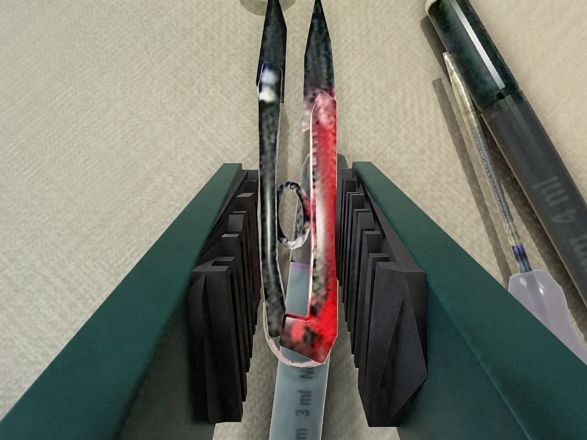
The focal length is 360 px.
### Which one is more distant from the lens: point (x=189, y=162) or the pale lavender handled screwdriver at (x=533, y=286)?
Point (x=189, y=162)

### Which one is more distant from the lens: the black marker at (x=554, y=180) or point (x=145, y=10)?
Point (x=145, y=10)

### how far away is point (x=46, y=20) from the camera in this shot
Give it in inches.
5.6 in

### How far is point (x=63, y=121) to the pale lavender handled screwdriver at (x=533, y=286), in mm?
176 mm

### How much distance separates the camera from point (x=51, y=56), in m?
0.141 m

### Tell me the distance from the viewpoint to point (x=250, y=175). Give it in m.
0.070 m

